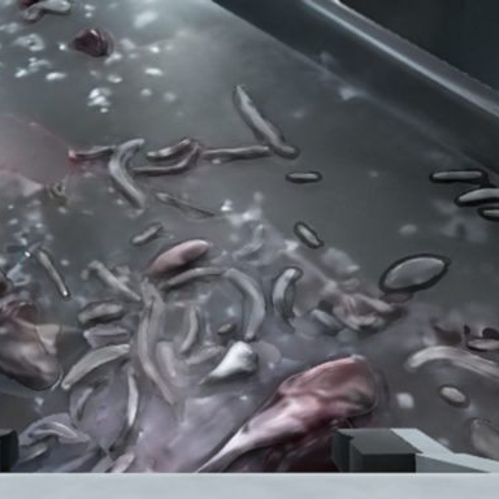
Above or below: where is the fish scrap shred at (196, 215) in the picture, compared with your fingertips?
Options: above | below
above

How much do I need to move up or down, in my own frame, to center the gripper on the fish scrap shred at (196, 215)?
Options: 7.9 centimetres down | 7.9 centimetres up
7.9 centimetres up

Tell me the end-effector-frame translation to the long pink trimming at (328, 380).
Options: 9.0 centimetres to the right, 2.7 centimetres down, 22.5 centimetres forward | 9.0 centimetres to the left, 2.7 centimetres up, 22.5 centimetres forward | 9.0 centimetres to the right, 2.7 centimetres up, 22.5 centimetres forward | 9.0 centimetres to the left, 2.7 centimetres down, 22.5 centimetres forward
9.0 centimetres to the right, 2.7 centimetres down, 22.5 centimetres forward

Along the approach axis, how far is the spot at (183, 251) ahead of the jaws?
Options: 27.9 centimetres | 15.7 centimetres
27.9 centimetres

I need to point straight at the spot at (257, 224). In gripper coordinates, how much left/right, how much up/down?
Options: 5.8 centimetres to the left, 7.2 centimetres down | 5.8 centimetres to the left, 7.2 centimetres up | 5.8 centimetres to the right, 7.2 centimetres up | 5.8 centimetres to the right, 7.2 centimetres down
5.8 centimetres to the right, 7.2 centimetres up

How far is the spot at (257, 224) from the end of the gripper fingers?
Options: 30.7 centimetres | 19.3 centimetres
30.7 centimetres

